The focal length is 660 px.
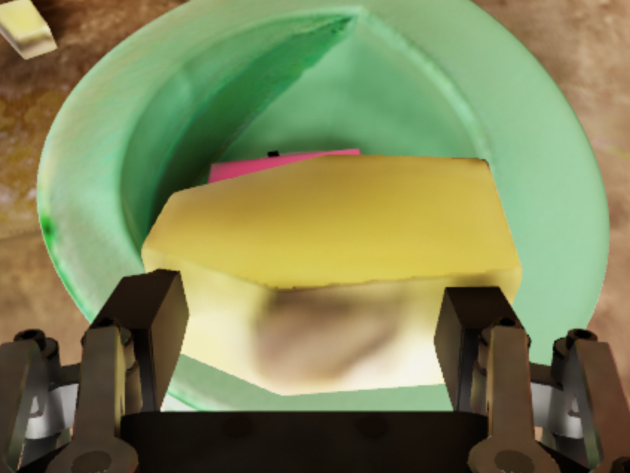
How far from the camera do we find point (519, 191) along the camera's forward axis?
267 millimetres

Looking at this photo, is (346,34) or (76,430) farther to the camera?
(346,34)

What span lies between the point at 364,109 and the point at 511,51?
0.090m

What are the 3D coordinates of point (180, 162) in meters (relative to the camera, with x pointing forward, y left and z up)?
(0.355, 0.073, 0.040)

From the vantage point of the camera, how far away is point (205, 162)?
38.6 cm

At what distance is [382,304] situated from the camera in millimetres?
153

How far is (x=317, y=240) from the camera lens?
0.159 m

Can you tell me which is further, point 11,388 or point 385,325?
point 385,325

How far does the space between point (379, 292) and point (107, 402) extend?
0.072 meters

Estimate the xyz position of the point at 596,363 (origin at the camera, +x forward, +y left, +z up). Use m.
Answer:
(0.103, -0.044, -0.020)

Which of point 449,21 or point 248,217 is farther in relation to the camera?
point 449,21

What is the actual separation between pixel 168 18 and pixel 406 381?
0.670 feet

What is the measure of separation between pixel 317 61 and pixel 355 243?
203 mm

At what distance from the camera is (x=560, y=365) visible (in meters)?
0.120

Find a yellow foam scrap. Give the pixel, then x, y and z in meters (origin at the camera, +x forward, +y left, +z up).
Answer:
(254, 265), at (0.154, 0.014, -0.007)

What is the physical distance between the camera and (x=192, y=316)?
0.572ft

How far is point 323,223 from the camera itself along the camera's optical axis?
0.163 m

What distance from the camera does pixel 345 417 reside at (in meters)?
0.101
